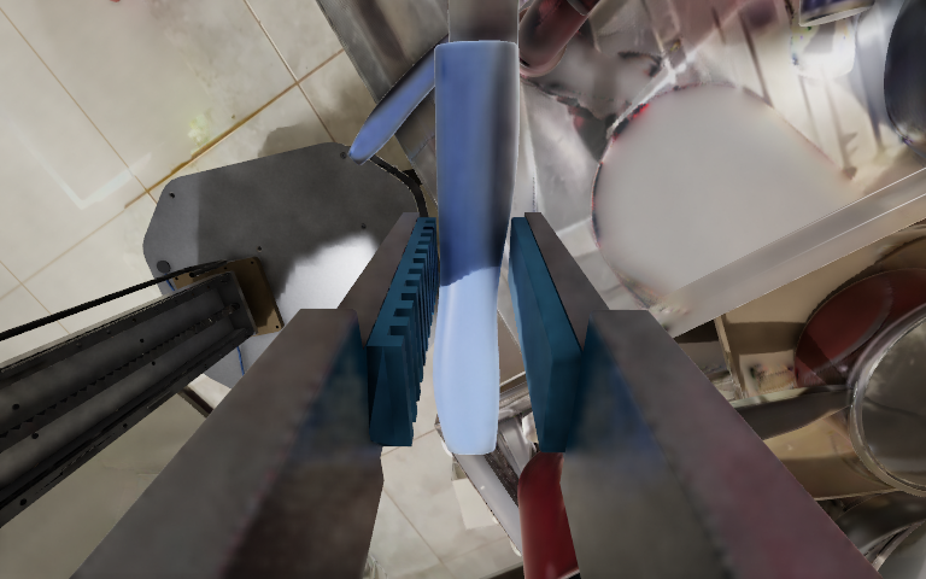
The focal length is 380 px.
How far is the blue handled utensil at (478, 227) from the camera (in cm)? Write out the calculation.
Physical size ≈ 1.5 cm
Edge pixels: (439, 227), (507, 227)
Apparent size = 507 − 439 = 68 px
Distance = focal length × physical size ÷ apparent size = 380 × 1.5 ÷ 68 = 8.4 cm
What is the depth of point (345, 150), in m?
0.733
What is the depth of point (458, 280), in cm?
8.5
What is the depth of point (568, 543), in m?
0.295
